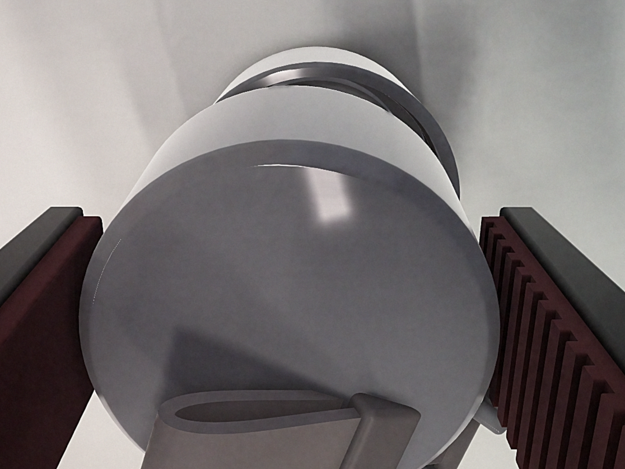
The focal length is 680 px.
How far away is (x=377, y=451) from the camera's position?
0.085 metres

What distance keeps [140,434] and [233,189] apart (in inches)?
1.41

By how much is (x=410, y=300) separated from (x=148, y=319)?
0.031 m

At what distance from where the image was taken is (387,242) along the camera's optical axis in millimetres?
76

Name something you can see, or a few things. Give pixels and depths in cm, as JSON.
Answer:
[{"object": "grey lid", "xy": [232, 310], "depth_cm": 8.0}]

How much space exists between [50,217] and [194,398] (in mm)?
34

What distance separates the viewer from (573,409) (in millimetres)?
65

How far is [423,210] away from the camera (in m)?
0.075

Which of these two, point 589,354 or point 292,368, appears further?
point 292,368

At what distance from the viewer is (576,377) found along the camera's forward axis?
0.208ft

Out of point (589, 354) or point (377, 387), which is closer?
point (589, 354)

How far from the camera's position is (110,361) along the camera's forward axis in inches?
3.26

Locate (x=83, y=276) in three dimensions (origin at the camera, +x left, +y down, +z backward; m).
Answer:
(0.029, 0.005, -0.087)

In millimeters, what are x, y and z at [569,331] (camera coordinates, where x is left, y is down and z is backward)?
(-25, 9, -66)

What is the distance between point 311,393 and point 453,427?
0.062ft

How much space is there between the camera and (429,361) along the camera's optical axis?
83mm

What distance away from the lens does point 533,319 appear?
75mm
